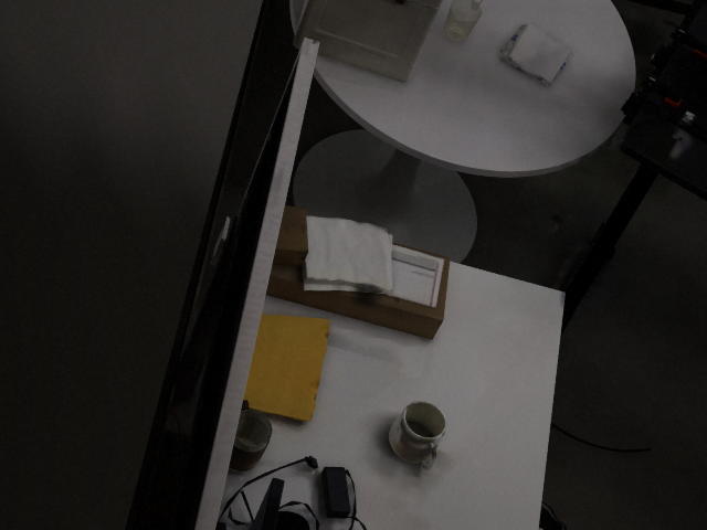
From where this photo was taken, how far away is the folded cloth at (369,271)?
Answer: 448 centimeters
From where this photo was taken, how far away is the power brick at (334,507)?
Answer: 418 centimeters
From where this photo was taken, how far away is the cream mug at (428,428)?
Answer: 438 centimeters
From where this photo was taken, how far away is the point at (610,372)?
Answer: 560 centimeters
